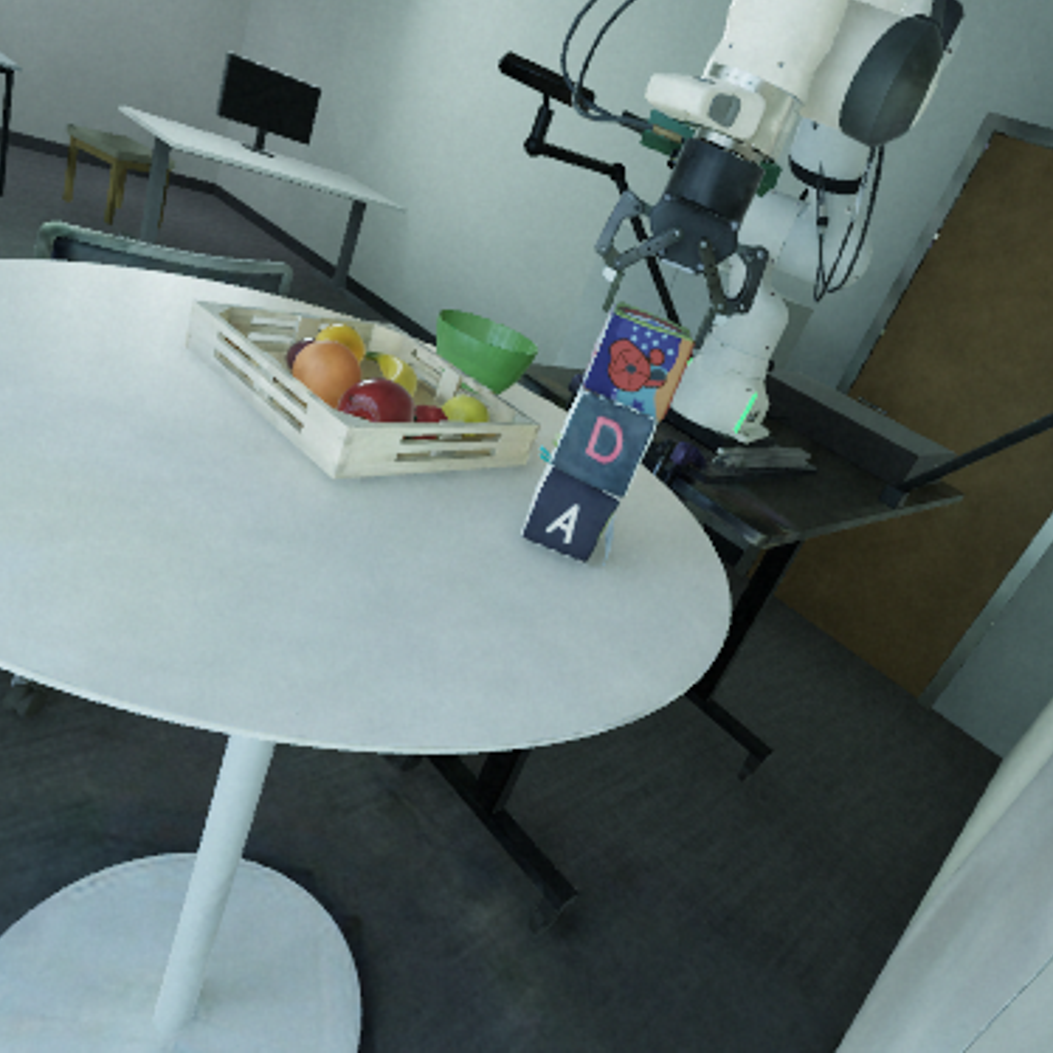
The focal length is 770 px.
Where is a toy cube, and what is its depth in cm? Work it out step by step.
Location: (556, 516)
Opposite edges: (532, 499), (613, 532)
Apparent span = sqrt((613 - 532)**2 + (532 - 499)**2) = 87 px
Real span ~ 8.6 cm
Depth = focal length * real span / apparent span = 770 * 8.6 / 87 = 76.1 cm
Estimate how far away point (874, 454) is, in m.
1.779
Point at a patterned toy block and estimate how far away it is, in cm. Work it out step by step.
Location: (598, 437)
Opposite edges: (580, 479), (615, 399)
Apparent span = sqrt((615 - 580)**2 + (479 - 399)**2) = 87 px
Real span ~ 8.4 cm
Depth = focal length * real span / apparent span = 770 * 8.4 / 87 = 74.3 cm
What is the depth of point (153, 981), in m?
1.261
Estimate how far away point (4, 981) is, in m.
1.184
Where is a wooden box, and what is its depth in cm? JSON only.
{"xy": [347, 457], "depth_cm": 72.4}
